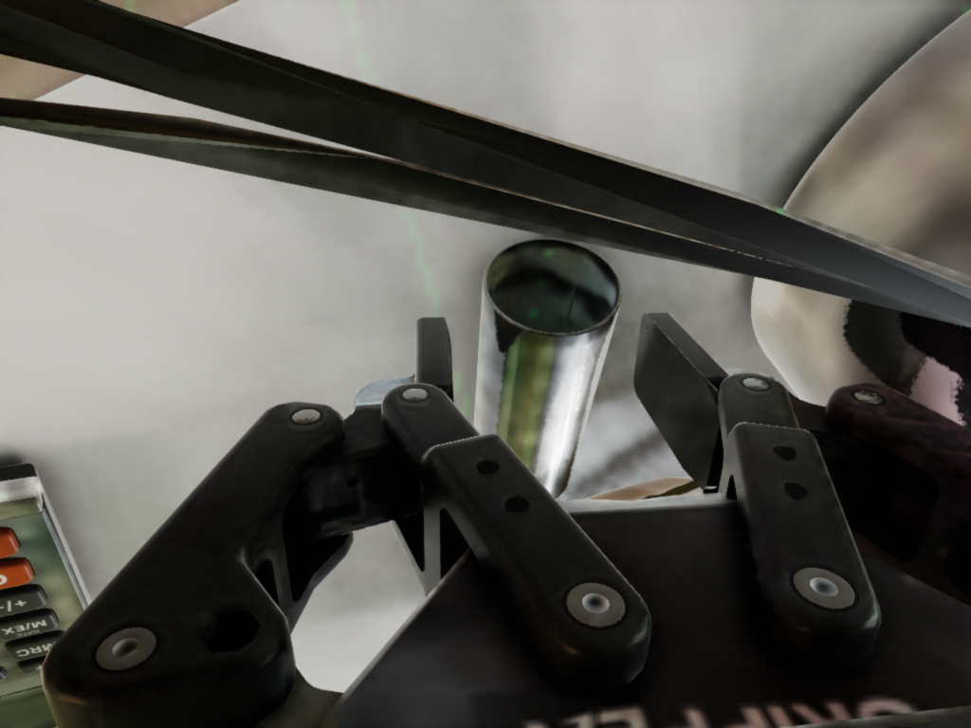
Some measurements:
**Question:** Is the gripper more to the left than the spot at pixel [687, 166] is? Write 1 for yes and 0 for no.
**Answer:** 1

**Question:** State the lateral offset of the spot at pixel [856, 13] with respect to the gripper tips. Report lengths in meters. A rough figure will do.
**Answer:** 0.07 meters right.

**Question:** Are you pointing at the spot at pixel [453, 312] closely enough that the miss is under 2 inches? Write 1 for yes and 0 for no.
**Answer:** 1

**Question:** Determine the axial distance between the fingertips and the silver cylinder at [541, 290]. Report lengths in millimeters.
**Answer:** I'd say 16 millimeters.

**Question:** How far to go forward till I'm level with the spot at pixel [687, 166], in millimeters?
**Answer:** 15 millimeters from the fingertips.

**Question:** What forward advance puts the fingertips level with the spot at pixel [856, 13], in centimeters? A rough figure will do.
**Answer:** 1 centimeter forward.

